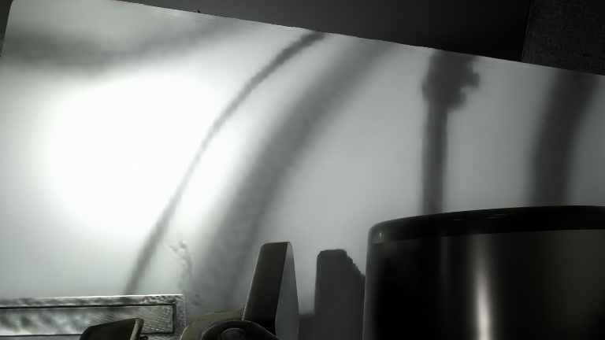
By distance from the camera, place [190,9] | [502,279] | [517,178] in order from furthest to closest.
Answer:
[190,9] > [517,178] > [502,279]

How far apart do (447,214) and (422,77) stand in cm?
6.5

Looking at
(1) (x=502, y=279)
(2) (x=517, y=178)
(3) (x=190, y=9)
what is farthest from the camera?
(3) (x=190, y=9)

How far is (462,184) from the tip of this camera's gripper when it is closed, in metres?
0.021

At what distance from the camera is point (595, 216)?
128 millimetres

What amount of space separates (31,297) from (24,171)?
0.036 metres

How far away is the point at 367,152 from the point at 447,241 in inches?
2.38

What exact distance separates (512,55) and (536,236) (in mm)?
132

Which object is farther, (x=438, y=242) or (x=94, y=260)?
(x=94, y=260)

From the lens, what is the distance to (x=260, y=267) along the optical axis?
5.59 inches

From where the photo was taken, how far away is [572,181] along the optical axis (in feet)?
0.592

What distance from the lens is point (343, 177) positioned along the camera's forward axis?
0.185m

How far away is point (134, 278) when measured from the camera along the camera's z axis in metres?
0.188

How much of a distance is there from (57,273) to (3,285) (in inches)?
0.64

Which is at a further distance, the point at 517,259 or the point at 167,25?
the point at 167,25

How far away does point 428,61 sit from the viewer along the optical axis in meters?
0.185

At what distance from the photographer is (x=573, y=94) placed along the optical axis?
0.182 meters

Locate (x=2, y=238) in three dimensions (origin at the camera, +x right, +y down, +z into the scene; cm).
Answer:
(-8.6, 2.0, 19.2)

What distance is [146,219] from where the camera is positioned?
0.620ft

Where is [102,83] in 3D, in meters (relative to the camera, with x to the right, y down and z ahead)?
(-0.058, -0.025, 0.192)

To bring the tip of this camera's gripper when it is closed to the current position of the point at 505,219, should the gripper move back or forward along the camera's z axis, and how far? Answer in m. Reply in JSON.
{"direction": "back", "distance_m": 0.042}

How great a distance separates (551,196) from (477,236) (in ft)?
0.212

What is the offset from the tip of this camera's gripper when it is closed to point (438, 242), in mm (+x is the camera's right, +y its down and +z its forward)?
(-15, -5, -38)

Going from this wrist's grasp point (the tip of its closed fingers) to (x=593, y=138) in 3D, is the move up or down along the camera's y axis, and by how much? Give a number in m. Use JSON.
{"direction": "up", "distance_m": 0.027}

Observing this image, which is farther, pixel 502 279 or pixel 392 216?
pixel 392 216

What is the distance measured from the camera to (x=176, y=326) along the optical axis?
18.5 cm

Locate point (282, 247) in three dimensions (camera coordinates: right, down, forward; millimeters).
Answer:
(-5, 17, 150)
